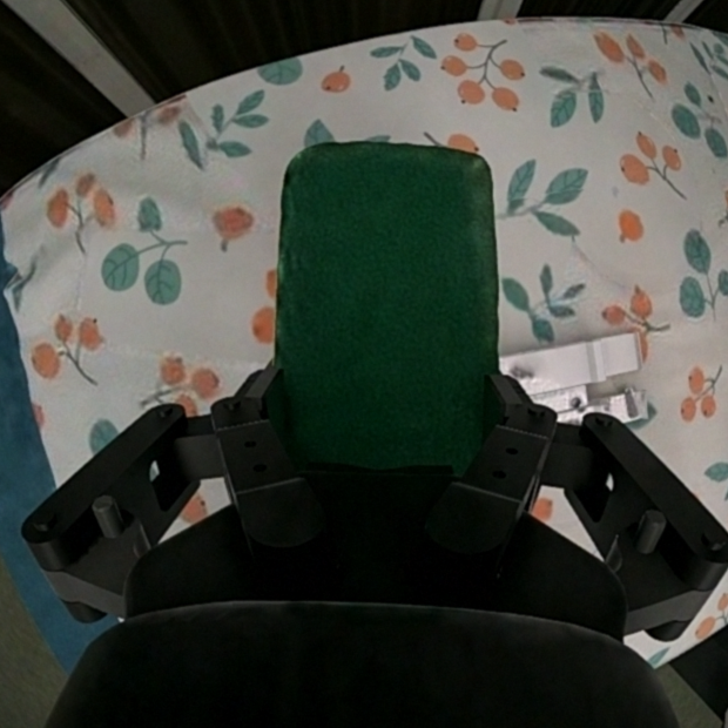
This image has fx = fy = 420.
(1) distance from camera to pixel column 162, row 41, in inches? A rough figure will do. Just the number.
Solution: 16
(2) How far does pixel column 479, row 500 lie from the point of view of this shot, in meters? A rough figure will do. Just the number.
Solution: 0.06
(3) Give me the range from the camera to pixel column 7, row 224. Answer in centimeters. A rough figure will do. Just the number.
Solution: 27
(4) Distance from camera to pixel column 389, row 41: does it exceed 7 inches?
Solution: yes
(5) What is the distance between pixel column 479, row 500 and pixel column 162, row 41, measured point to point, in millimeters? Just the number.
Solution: 657
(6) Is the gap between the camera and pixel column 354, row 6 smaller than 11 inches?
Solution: no
